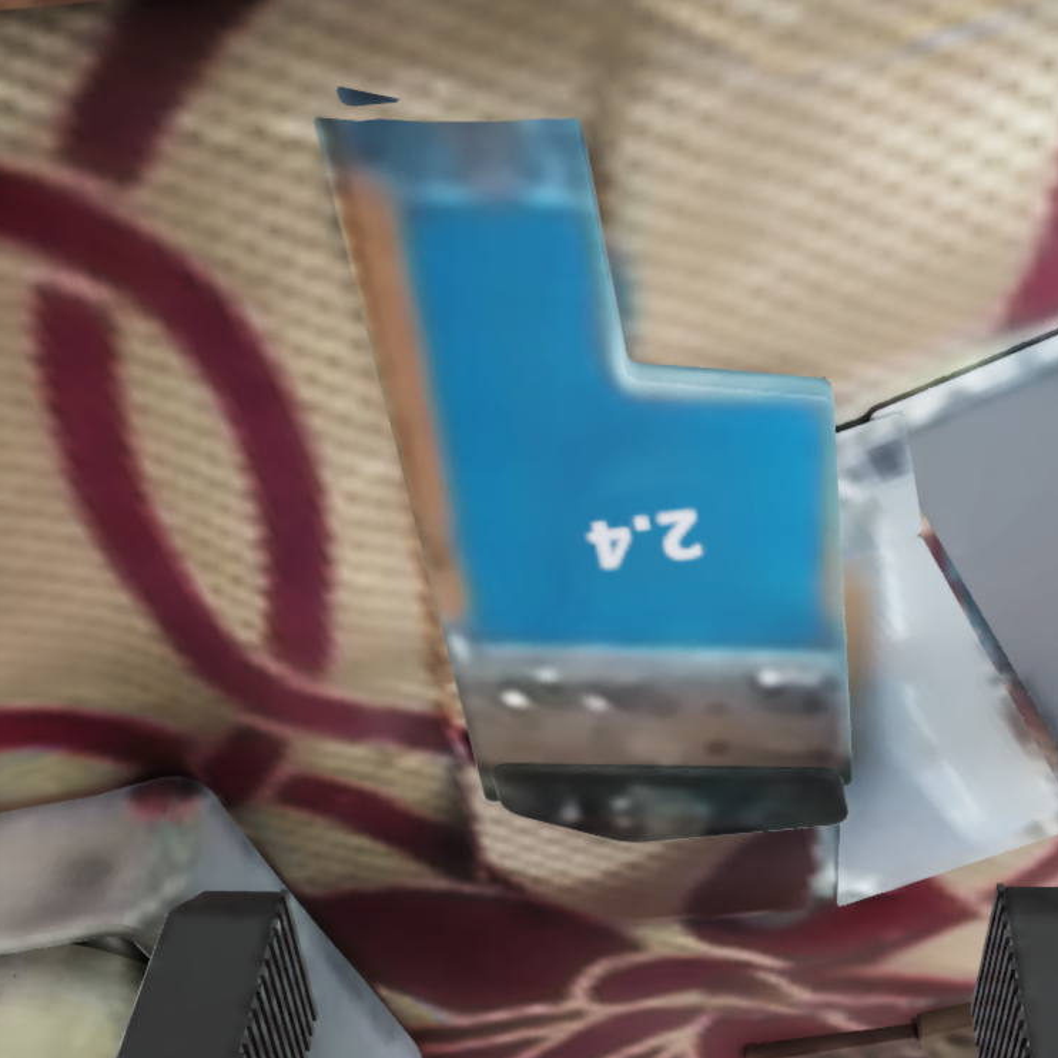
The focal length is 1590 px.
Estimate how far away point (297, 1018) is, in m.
0.127
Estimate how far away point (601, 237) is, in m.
0.129
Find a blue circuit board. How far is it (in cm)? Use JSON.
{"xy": [601, 482], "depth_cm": 14.7}
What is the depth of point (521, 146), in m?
0.123
